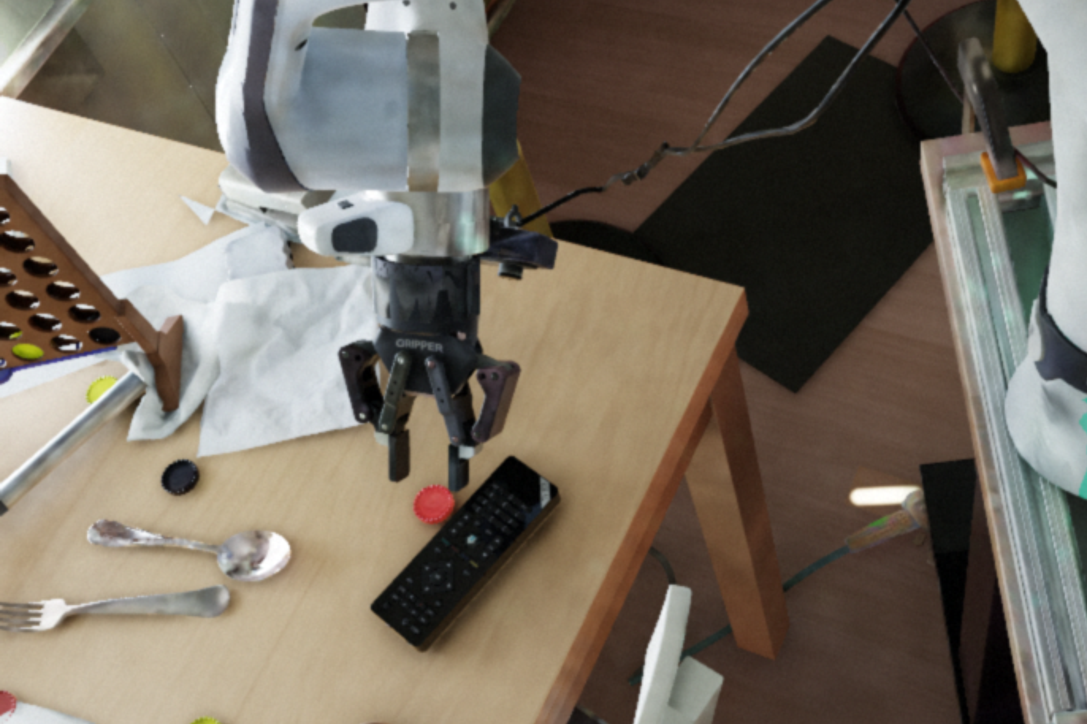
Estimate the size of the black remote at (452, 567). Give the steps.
Actual size ≈ 16.0 cm
Endpoints: (394, 632), (537, 473)
Size in pixels = √((537 − 394)² + (632 − 473)²) = 214 px
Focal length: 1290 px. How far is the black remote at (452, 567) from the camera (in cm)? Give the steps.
Distance from the camera = focal length × actual size / size in pixels = 1290 × 16.0 / 214 = 96.4 cm
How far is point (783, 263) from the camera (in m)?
1.965
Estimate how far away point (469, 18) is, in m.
0.822
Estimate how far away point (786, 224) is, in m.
1.999
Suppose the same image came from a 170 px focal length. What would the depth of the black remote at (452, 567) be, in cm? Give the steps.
Distance from the camera = focal length × actual size / size in pixels = 170 × 16.0 / 214 = 12.7 cm
